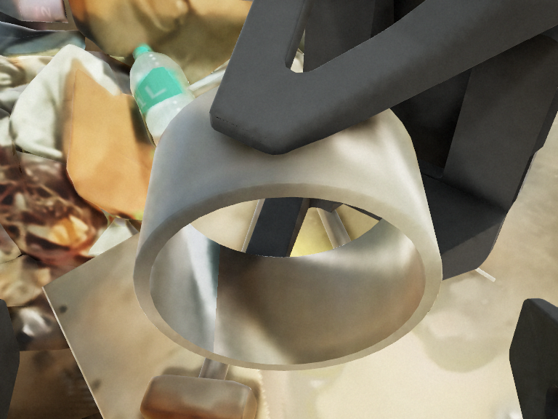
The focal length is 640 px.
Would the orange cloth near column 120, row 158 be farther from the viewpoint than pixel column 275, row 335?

Yes.

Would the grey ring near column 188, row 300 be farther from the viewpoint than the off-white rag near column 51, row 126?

No.

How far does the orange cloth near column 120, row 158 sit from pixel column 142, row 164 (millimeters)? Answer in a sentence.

Measured point to point, pixel column 142, row 164 and the orange cloth near column 120, row 158 are 29 millimeters apart.

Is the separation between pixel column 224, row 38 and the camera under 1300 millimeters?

Yes.

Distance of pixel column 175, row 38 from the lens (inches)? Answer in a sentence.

The distance between the lens and pixel column 175, row 38 is 37.2 inches.

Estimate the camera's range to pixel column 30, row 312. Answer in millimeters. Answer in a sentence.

The camera is separated from pixel column 30, row 312 by 755 millimeters.

